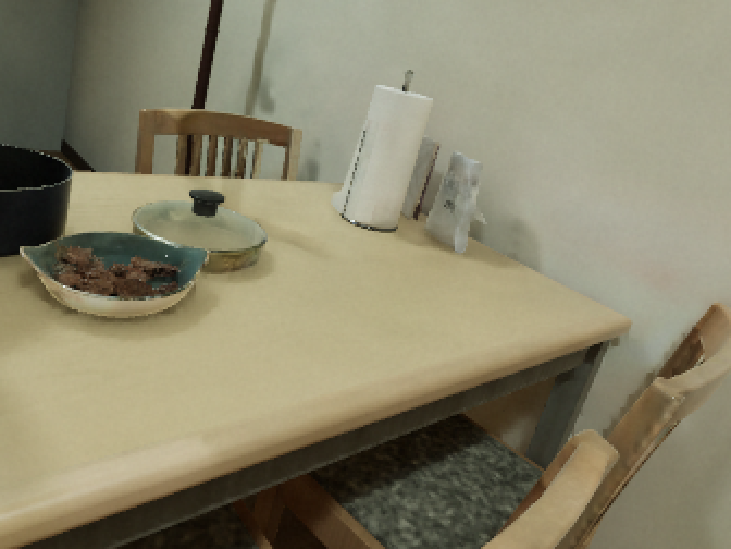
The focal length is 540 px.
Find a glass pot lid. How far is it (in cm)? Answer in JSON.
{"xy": [203, 221], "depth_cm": 79.5}
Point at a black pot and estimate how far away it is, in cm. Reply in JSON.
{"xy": [7, 197], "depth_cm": 63.0}
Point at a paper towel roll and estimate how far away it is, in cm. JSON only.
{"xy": [388, 173], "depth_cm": 109.4}
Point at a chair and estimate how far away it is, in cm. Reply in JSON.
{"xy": [290, 136], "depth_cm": 155.7}
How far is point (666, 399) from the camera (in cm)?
52.8
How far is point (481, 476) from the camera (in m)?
0.99
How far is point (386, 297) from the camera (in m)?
0.82
